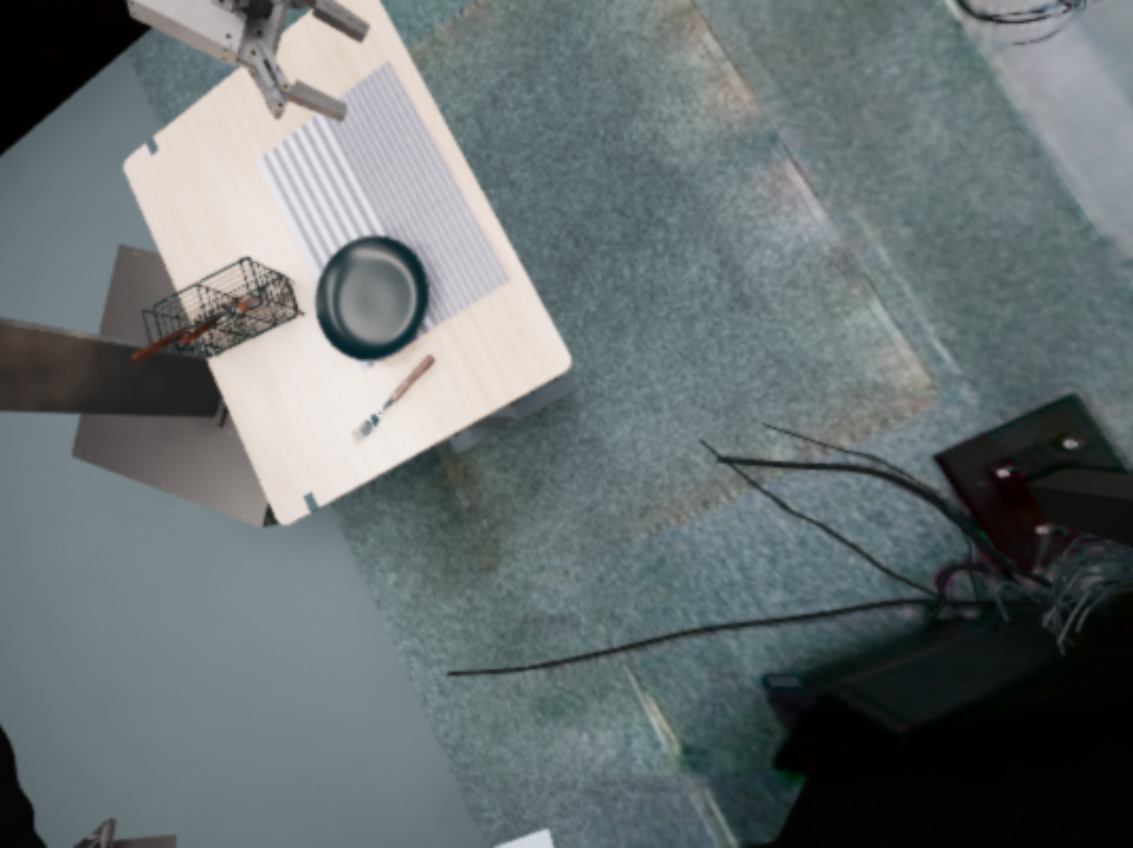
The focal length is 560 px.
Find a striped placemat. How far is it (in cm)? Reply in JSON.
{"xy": [381, 158], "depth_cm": 96.9}
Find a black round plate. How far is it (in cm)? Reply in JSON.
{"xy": [379, 307], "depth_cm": 95.7}
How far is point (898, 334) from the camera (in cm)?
135.0
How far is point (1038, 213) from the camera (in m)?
1.28
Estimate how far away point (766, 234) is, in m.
1.43
